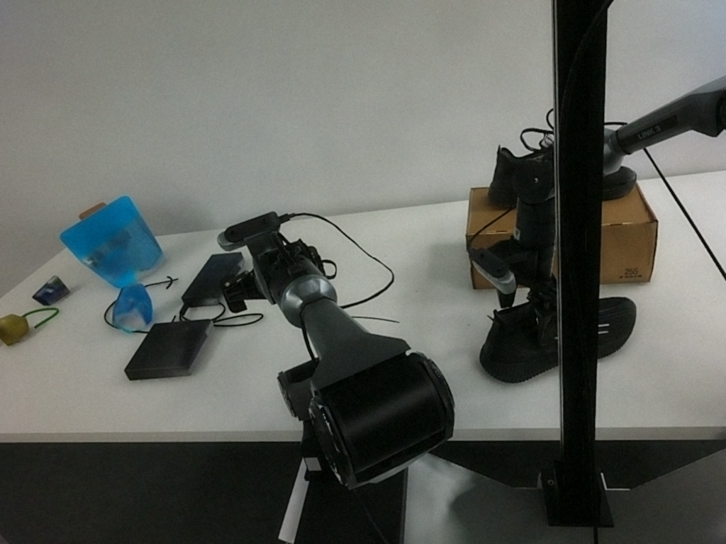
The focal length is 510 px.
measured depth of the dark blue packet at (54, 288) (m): 1.33
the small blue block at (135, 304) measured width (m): 0.09
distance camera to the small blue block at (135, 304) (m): 1.12
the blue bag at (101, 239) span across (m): 0.19
